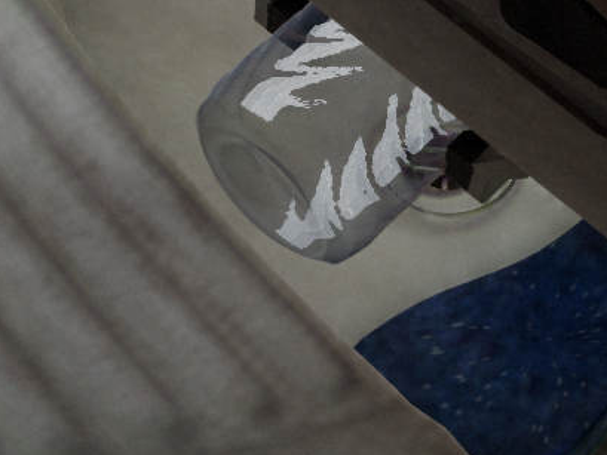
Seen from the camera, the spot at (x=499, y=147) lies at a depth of 17.2 in.
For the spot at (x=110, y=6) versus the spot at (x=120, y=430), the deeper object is the spot at (x=110, y=6).
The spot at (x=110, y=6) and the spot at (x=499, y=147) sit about 12.5 in from each other.
